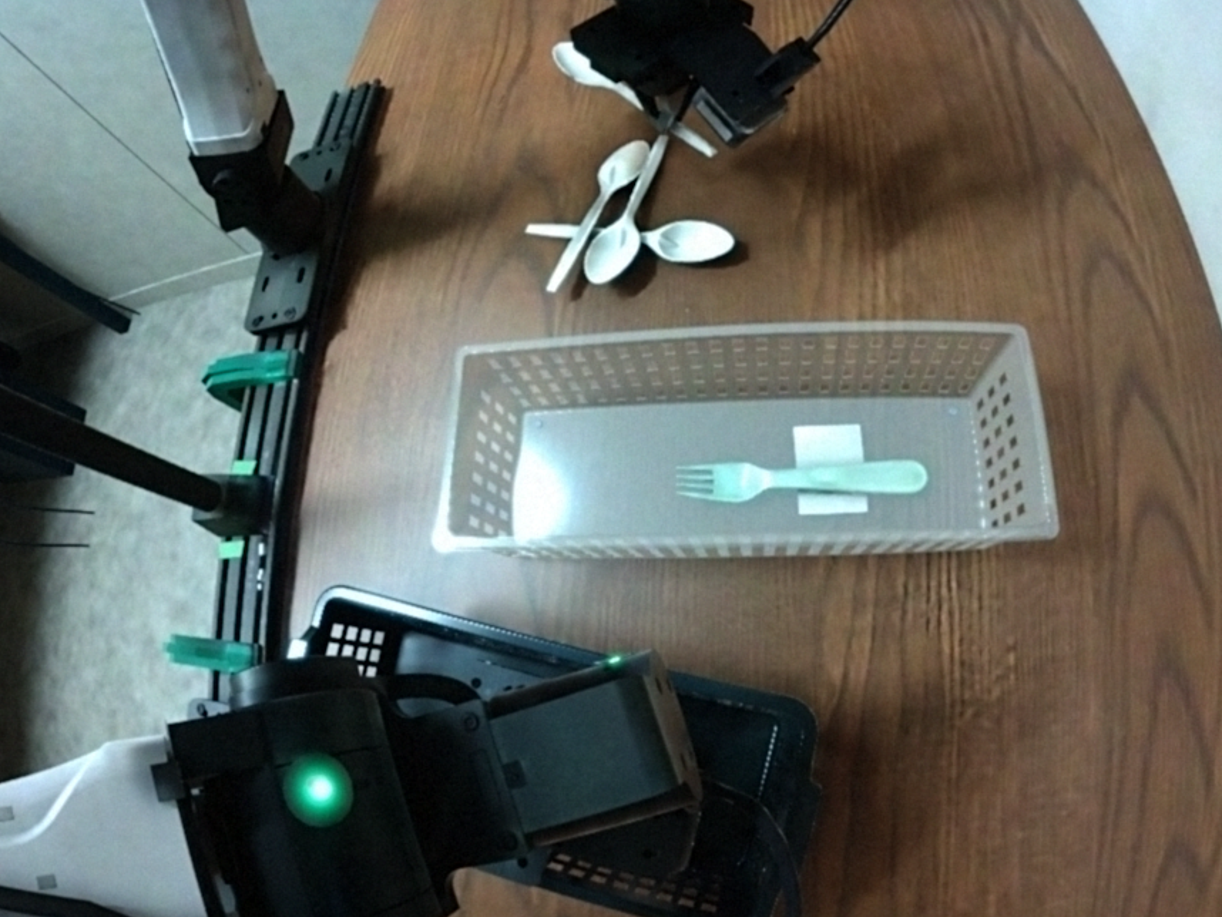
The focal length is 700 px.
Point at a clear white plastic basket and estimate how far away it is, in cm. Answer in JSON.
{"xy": [618, 466], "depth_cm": 46.2}
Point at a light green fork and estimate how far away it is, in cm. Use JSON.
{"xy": [826, 477], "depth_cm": 42.4}
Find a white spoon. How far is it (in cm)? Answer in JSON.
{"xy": [617, 239], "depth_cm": 49.6}
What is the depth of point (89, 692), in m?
1.390
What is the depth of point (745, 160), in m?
0.505
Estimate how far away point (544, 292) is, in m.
0.508
